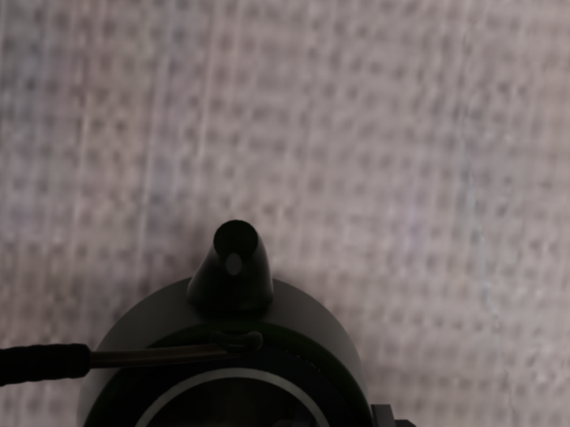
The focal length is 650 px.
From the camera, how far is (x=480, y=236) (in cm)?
25.1

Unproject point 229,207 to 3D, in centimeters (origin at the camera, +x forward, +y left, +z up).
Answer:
(24.7, 2.1, 0.2)

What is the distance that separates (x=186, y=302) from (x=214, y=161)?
0.218ft

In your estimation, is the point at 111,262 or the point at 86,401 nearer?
the point at 86,401

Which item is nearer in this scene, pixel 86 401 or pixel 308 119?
pixel 86 401

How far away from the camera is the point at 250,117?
24.5 centimetres

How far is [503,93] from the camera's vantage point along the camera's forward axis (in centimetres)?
24.7

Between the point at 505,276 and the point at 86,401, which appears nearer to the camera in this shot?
the point at 86,401

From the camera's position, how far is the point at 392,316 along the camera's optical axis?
25.2 centimetres

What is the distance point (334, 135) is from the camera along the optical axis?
9.70 inches

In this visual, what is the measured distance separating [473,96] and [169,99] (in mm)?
115

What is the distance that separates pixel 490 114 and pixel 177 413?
0.160 m

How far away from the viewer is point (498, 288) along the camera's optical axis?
0.828 feet

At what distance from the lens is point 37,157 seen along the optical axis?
24.4cm

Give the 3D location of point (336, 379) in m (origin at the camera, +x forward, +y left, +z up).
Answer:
(0.181, -0.015, -0.047)

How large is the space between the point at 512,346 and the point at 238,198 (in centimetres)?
12.4

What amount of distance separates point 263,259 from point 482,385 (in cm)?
12.4

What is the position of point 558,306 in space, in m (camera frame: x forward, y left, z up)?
(0.254, -0.110, -0.037)

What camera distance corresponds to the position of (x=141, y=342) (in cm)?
18.4

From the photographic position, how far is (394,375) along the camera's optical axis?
254 millimetres

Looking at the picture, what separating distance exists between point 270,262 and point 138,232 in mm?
50
